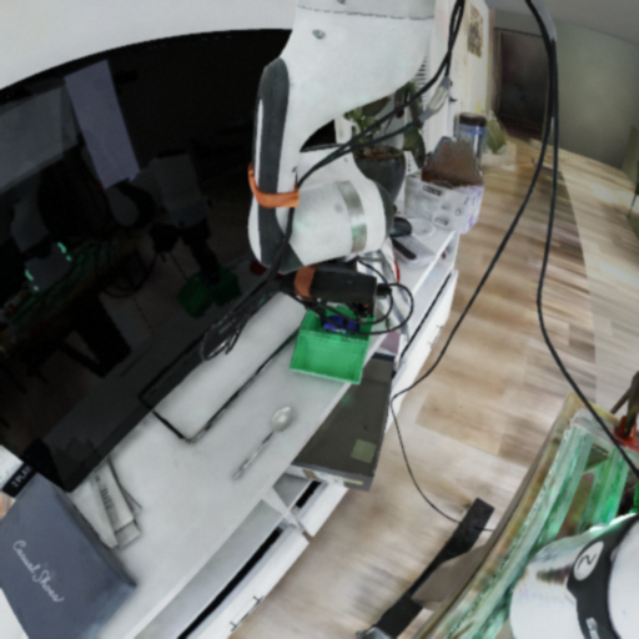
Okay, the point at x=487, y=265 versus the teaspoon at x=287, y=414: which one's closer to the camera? the teaspoon at x=287, y=414
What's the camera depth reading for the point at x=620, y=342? 129.9cm
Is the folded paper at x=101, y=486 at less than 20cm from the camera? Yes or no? no
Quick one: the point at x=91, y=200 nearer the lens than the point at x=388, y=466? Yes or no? yes
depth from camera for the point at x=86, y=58 25.7cm
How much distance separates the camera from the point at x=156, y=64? 34.4cm
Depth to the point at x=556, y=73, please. 17.5cm
